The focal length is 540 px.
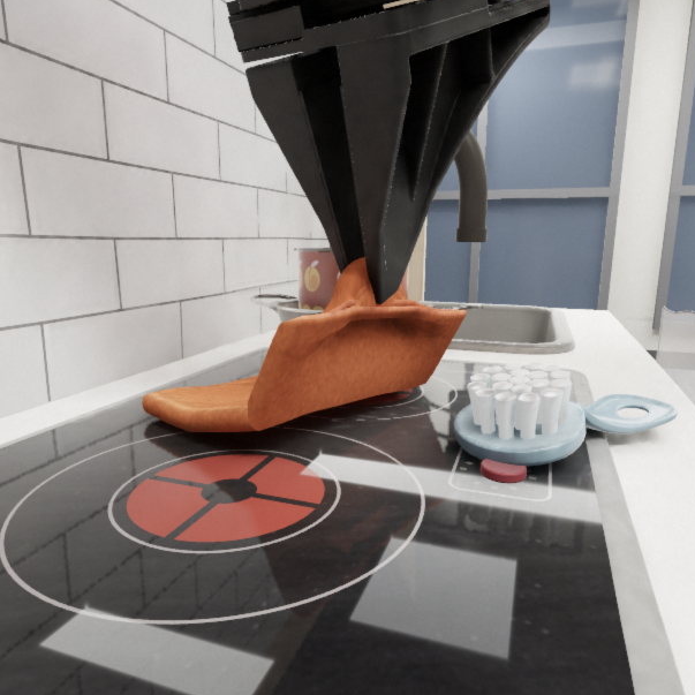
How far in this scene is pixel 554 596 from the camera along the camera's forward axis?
106 mm

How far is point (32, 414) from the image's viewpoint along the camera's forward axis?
229 mm

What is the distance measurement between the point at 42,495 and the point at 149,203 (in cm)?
19.4

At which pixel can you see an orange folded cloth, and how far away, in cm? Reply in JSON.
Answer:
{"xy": [327, 349], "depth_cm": 18.3}

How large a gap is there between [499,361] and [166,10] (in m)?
0.277

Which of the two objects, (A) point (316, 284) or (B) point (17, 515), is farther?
(A) point (316, 284)

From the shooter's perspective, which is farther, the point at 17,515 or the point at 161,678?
the point at 17,515

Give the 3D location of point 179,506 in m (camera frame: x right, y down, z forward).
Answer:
(-0.044, 0.042, 0.141)

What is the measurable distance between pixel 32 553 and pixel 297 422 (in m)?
0.103

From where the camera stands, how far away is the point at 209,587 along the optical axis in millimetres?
109

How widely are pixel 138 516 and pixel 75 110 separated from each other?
20.2 centimetres

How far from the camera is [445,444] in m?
0.186

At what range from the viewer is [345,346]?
19.0cm

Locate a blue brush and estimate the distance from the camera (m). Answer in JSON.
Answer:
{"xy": [510, 420], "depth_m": 0.164}

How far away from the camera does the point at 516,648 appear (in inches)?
3.64

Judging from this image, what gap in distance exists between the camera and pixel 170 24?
1.001ft

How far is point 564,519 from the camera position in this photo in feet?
0.446

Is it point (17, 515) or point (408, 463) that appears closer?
point (17, 515)

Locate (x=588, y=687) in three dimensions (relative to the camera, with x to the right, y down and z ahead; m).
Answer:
(0.038, 0.053, 0.084)
